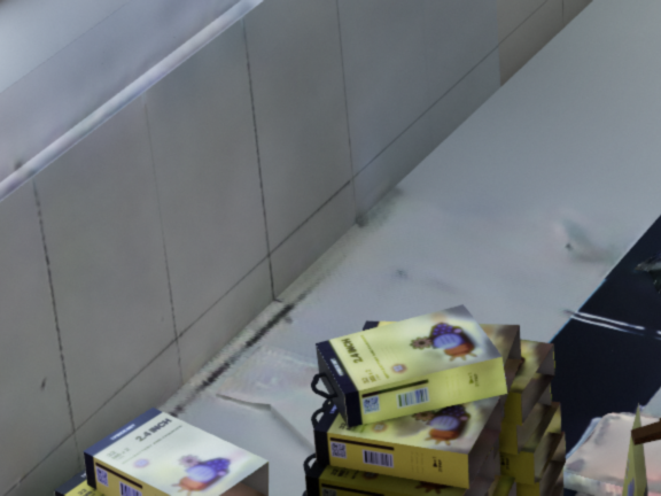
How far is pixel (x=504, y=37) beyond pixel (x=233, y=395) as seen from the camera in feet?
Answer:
Around 2.5 ft
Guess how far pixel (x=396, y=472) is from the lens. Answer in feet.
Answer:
Around 9.0 ft
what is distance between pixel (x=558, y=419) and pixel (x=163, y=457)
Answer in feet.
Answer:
Around 1.8 ft
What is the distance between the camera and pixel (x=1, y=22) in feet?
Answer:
Around 10.1 ft
